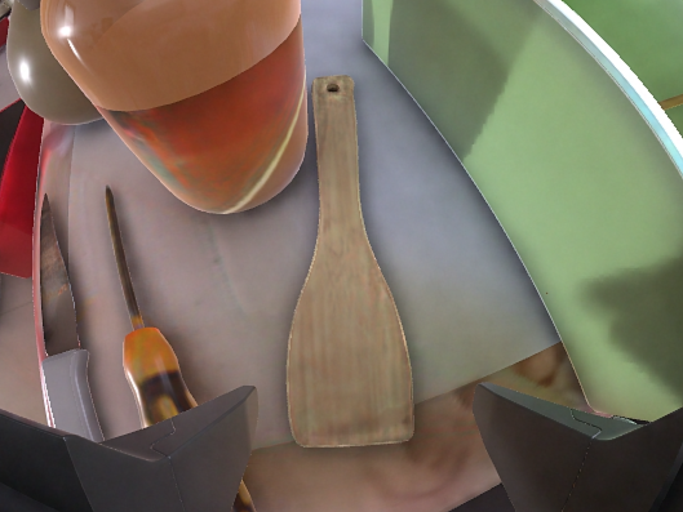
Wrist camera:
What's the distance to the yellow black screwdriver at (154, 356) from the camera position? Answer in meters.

about 0.126 metres

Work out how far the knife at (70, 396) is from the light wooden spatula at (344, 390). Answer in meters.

about 0.136 metres

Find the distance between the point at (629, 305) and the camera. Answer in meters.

about 0.098 metres

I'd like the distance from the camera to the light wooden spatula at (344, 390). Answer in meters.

about 0.140 metres

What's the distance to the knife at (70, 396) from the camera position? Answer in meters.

about 0.126 metres

